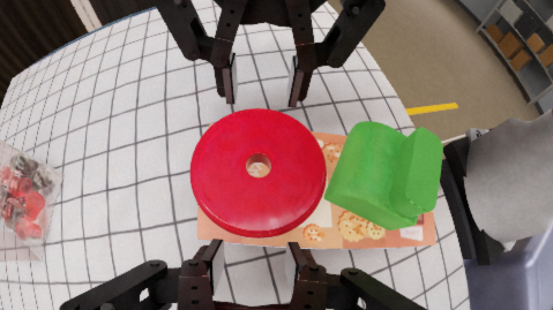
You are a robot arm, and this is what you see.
- How much must you move, and which ways, to put your fingers on the red round disc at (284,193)?
A. right 0.020 m, up 0.041 m, forward 0.012 m
B. right 0.020 m, down 0.041 m, forward 0.012 m
- A.
- How much must you move, and which ways, to put your fingers on the surface at (182,91)?
A. right 0.088 m, down 0.144 m, forward 0.118 m
B. right 0.088 m, up 0.144 m, forward 0.118 m
C. left 0.088 m, down 0.144 m, forward 0.118 m
D. left 0.088 m, up 0.144 m, forward 0.118 m
- D.
- How much must you move, and which ways, to put your fingers on the surface at (338,75)?
A. right 0.104 m, down 0.171 m, forward 0.135 m
B. left 0.104 m, up 0.171 m, forward 0.135 m
C. right 0.104 m, up 0.171 m, forward 0.135 m
D. left 0.104 m, down 0.171 m, forward 0.135 m
- C.
